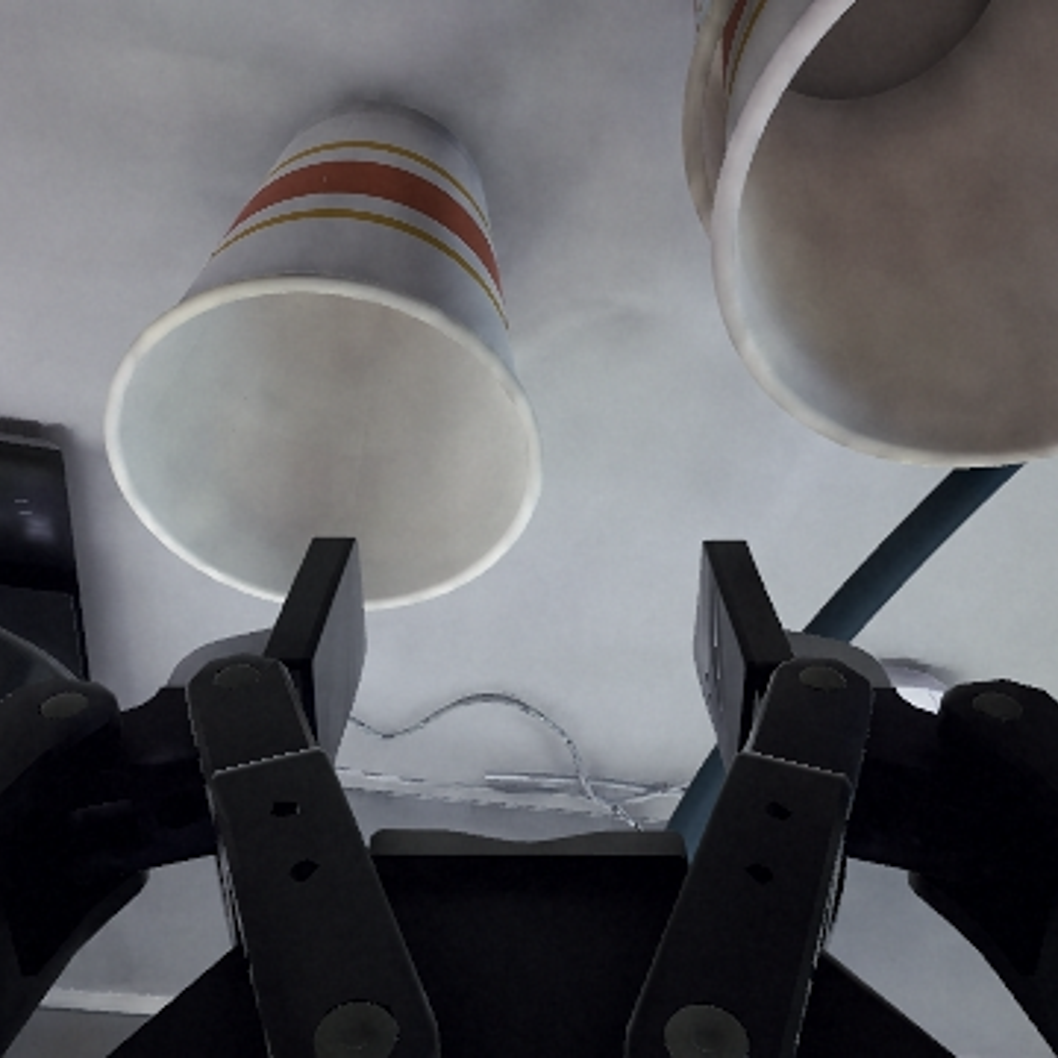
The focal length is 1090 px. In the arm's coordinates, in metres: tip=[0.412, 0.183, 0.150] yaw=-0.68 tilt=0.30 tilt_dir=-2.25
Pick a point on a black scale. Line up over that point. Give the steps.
Black scale: pixel (7, 568)
Going straight down, the gripper lands at: (528, 398)
Offset right in the image ≈ -0.183 m
Offset up in the image ≈ -0.146 m
Image right, in the arm's axes = (cos(yaw), sin(yaw)) = (cos(-0.68), sin(-0.68)) = (0.778, -0.629)
Image up, in the arm's axes = (-sin(yaw), cos(yaw)) = (0.629, 0.778)
Move = offset right × image right + offset up × image up = -0.183 × (0.778, -0.629) + (-0.146) × (0.629, 0.778) = (-0.234, 0.002) m
Target = tip + move = (0.412, 0.183) + (-0.234, 0.002) = (0.178, 0.185) m
Length of the move = √((-0.234)² + 0.002²) = 0.234 m
Lined up before moving (within 0.02 m)? 0.234 ≥ 0.02, so no
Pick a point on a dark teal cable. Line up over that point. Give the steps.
Dark teal cable: pixel (974, 486)
Going straight down, the gripper lands at: (528, 398)
Offset right in the image ≈ 0.083 m
Offset up in the image ≈ -0.006 m
Image right, in the arm's axes = (cos(yaw), sin(yaw)) = (cos(-0.68), sin(-0.68)) = (0.778, -0.629)
Image up, in the arm's axes = (-sin(yaw), cos(yaw)) = (0.629, 0.778)
Move = offset right × image right + offset up × image up = 0.083 × (0.778, -0.629) + (-0.006) × (0.629, 0.778) = (0.061, -0.057) m
Target = tip + move = (0.412, 0.183) + (0.061, -0.057) = (0.473, 0.126) m
Length of the move = √(0.061² + (-0.057)²) = 0.083 m
Lined up before moving (within 0.02 m)? 0.083 ≥ 0.02, so no
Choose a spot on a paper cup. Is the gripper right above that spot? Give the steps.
Paper cup: pixel (318, 357)
Going straight down, the gripper lands at: (528, 398)
Offset right in the image ≈ -0.057 m
Offset up in the image ≈ -0.044 m (measured parallel to the ground, though from here the point appears above the landing spot)
Image right, in the arm's axes = (cos(yaw), sin(yaw)) = (cos(-0.68), sin(-0.68)) = (0.778, -0.629)
Image up, in the arm's axes = (-sin(yaw), cos(yaw)) = (0.629, 0.778)
Move = offset right × image right + offset up × image up = -0.057 × (0.778, -0.629) + (-0.044) × (0.629, 0.778) = (-0.072, 0.002) m
Target = tip + move = (0.412, 0.183) + (-0.072, 0.002) = (0.340, 0.185) m
Length of the move = √((-0.072)² + 0.002²) = 0.072 m
Lined up (within 0.02 m)? 0.072 ≥ 0.02, so no
